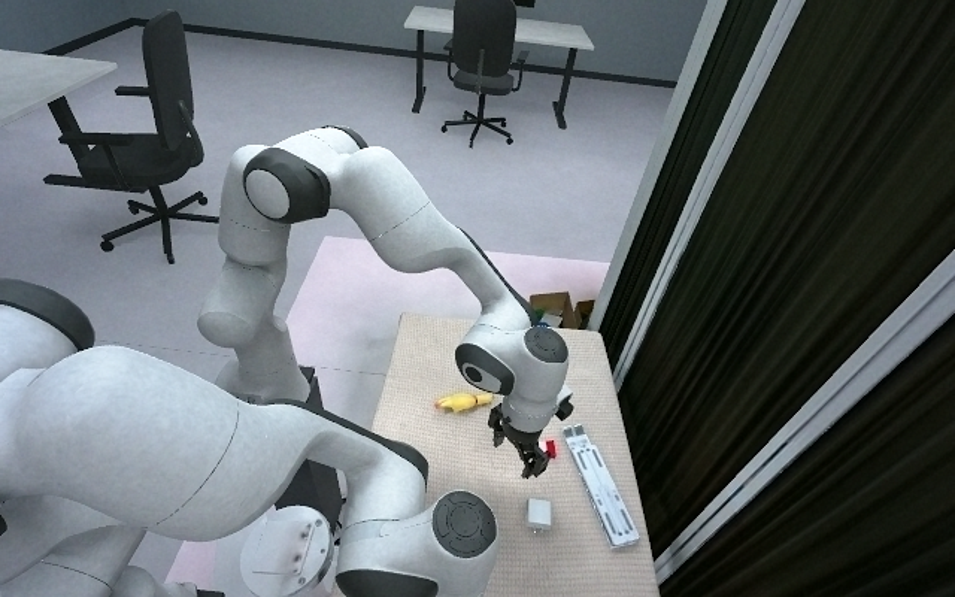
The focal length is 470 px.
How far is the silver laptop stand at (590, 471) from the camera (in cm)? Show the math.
Physical span ≈ 26.8 cm
Endpoints: (569, 427), (625, 544)
Apparent span = √((625 - 569)² + (544 - 427)²) = 130 px
Distance = focal length × physical span / apparent span = 470 × 26.8 / 130 = 96.9 cm
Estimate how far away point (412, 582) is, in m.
0.481
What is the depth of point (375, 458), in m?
0.548
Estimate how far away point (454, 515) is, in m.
0.491
